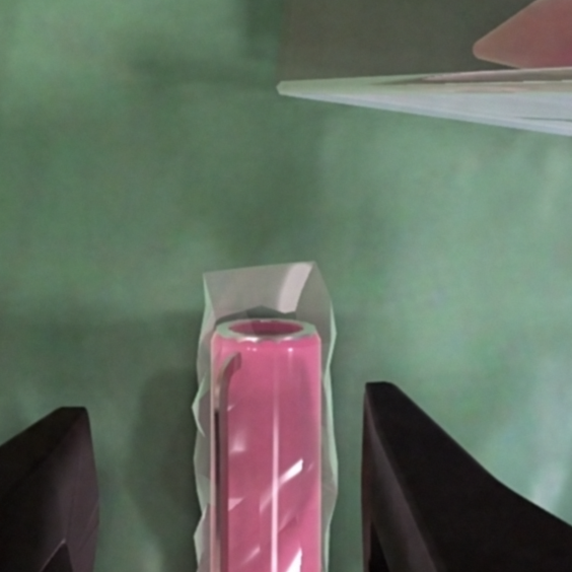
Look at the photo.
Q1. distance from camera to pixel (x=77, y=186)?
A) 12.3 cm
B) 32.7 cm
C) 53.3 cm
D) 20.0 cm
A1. A

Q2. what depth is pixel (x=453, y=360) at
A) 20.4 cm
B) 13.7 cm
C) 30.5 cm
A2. B

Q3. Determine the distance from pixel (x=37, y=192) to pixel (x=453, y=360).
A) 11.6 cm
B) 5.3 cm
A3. B

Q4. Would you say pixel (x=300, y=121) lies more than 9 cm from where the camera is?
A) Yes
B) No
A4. A

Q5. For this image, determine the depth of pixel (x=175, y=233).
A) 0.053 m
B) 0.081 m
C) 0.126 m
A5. C

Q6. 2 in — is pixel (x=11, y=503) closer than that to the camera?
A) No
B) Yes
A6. A

